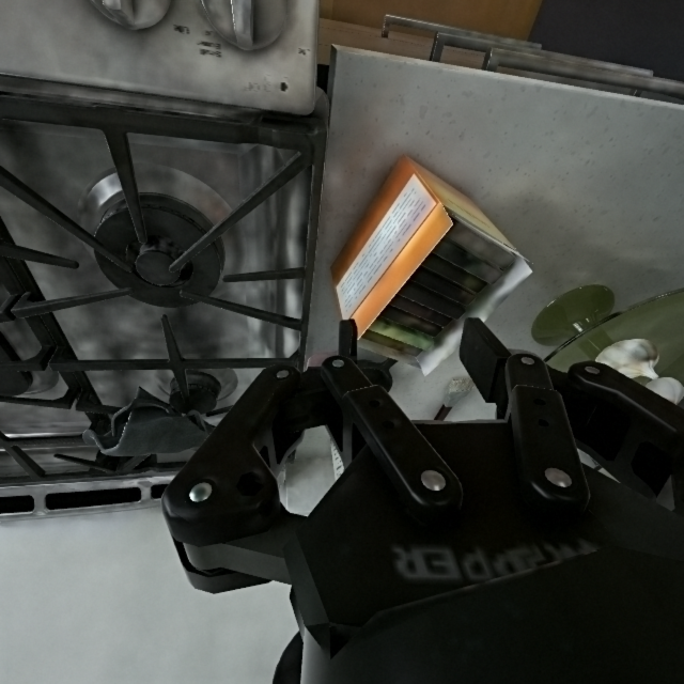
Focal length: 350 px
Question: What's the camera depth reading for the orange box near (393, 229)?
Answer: about 11.7 inches

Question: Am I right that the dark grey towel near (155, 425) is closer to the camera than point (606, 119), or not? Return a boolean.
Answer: false

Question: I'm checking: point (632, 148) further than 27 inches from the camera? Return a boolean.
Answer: false

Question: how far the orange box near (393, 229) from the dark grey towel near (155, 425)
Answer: about 13.1 inches

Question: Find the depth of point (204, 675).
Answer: about 18.8 inches

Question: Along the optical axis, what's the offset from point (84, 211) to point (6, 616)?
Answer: about 5.8 inches

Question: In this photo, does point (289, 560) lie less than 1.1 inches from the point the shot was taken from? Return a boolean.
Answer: false

